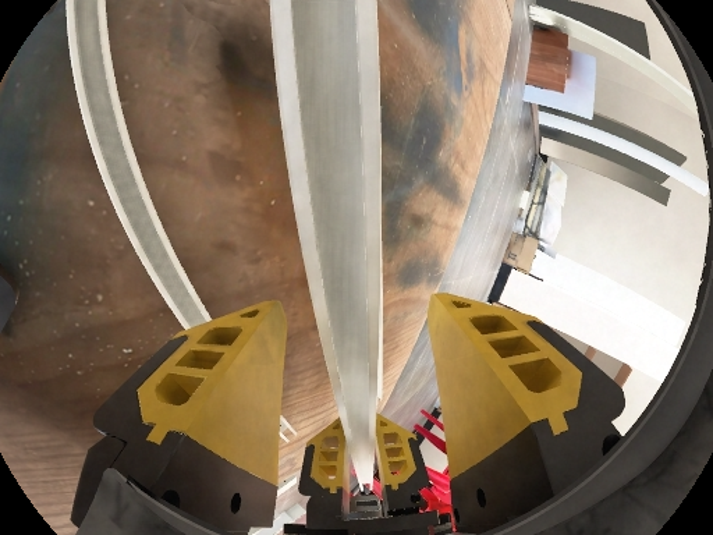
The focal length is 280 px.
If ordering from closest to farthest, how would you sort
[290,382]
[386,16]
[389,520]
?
[389,520]
[386,16]
[290,382]

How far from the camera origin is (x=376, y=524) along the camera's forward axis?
9.9cm

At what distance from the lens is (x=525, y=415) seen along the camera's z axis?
0.118 feet

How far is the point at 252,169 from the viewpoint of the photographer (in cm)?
18.2

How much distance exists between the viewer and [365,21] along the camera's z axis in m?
0.034

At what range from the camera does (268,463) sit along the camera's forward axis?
0.067 meters

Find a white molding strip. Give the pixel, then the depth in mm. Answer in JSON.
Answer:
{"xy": [113, 155], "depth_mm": 87}

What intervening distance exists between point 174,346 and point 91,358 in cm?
15.4

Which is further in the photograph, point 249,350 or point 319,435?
point 319,435

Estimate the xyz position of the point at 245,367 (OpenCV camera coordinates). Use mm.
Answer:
(-28, 25, 63)

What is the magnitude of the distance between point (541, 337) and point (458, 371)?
2.4 centimetres

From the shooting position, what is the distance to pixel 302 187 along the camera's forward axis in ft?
0.173

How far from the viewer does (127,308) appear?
0.459 feet

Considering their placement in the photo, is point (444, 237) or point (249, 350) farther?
point (444, 237)

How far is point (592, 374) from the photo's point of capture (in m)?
0.040

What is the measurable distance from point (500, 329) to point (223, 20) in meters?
0.218

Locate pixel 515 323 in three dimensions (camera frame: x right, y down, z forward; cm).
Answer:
(4.3, 1.5, 6.5)

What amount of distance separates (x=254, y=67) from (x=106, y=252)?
153 millimetres
